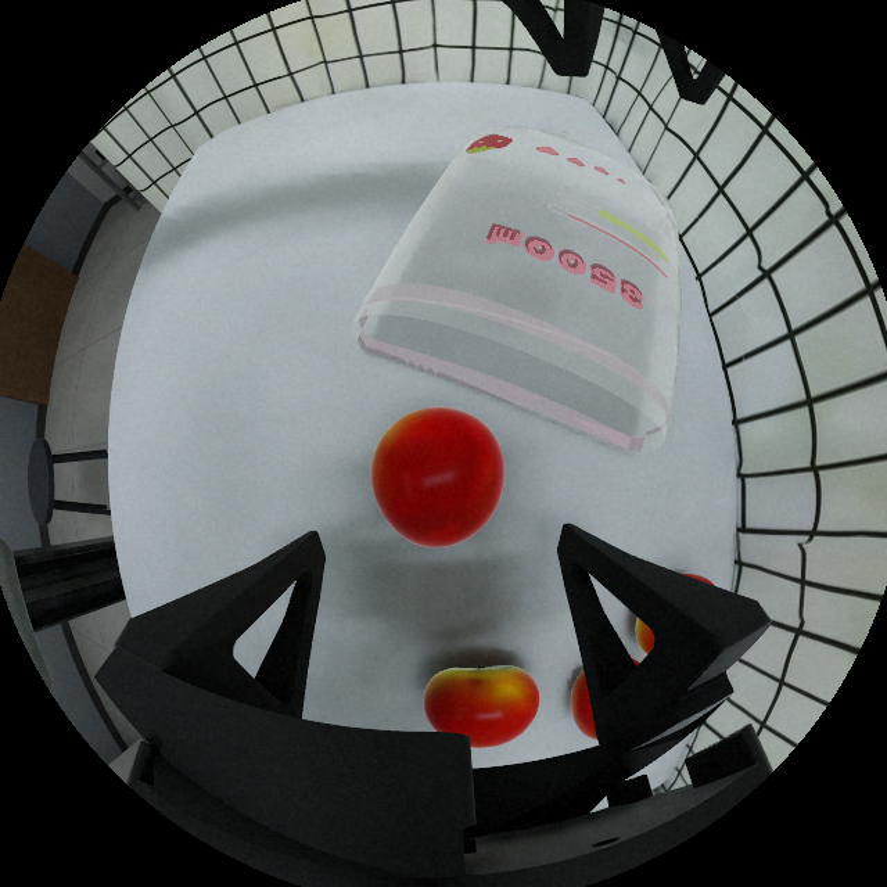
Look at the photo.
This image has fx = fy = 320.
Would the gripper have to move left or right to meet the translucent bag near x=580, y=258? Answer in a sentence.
To bring the tool in line with the translucent bag near x=580, y=258, nudge it right.

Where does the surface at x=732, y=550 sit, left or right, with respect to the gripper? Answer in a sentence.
Compared with the jaws, the surface at x=732, y=550 is off to the right.

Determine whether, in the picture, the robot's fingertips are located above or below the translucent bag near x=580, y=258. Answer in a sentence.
The robot's fingertips appear below the translucent bag near x=580, y=258 in the picture.

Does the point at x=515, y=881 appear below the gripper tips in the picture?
Yes.

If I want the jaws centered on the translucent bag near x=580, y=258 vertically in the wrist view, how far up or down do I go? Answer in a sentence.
The up/down offset of the translucent bag near x=580, y=258 from the tool axis, in the gripper's own frame, is 10.7 centimetres up.

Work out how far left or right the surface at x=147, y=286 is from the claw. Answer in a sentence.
To line the gripper up with the surface at x=147, y=286, it needs to move 32.1 centimetres left.

